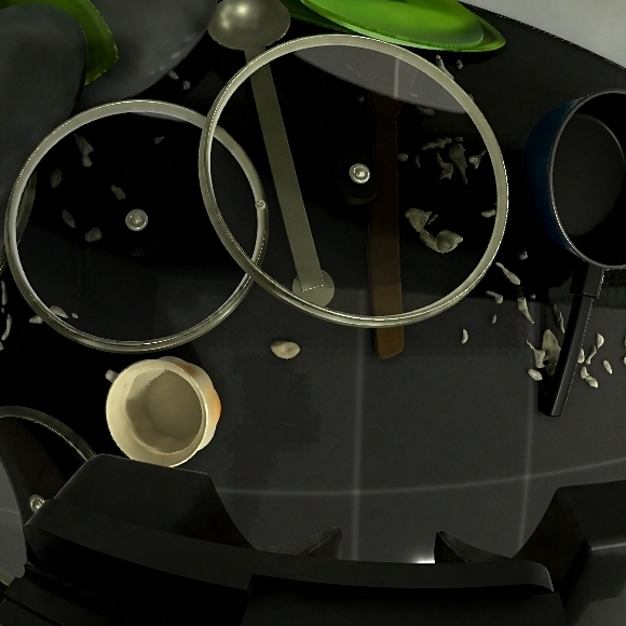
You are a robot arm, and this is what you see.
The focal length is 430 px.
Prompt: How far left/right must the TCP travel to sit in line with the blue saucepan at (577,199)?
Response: Right: 168 millimeters

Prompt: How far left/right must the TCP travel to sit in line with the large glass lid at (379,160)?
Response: Left: 17 millimeters

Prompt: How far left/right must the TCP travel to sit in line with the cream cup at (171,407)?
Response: Left: 154 millimeters

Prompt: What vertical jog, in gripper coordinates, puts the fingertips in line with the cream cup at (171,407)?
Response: Down: 31 millimeters

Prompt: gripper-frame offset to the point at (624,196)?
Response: Right: 227 millimeters, up: 104 millimeters and forward: 299 millimeters

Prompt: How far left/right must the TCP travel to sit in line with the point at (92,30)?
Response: Left: 251 millimeters

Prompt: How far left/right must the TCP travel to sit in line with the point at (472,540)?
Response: Right: 70 millimeters

